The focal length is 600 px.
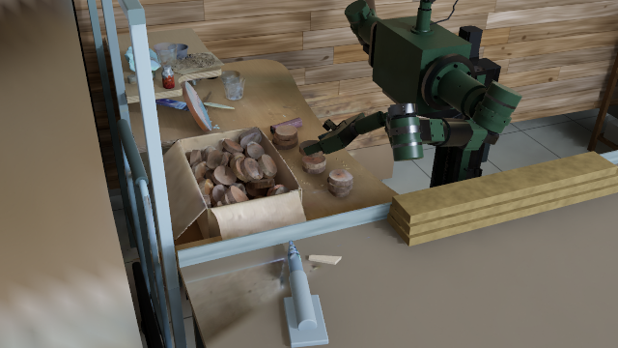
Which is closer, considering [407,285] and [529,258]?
[407,285]

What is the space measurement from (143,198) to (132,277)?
1.251 metres

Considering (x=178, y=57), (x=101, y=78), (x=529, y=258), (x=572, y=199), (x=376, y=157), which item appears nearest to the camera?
(x=529, y=258)

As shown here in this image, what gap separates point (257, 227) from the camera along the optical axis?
4.986 feet

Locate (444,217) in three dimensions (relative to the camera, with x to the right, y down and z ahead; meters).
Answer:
(0.307, 0.097, 1.354)

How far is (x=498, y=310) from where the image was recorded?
1174 mm

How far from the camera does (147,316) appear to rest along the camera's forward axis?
6.124 ft

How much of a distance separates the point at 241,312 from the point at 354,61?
1839 mm

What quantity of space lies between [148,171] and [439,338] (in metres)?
1.256

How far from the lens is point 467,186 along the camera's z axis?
1.422 metres

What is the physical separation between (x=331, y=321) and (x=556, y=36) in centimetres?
254.1

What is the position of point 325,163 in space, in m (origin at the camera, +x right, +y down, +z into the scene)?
(0.052, -0.031, 1.850)

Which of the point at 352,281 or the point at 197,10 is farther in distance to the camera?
the point at 197,10

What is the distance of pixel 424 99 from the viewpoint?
1.693m

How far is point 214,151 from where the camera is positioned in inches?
69.67

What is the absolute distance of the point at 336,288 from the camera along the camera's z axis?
121.6cm

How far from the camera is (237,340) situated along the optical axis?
1.095m

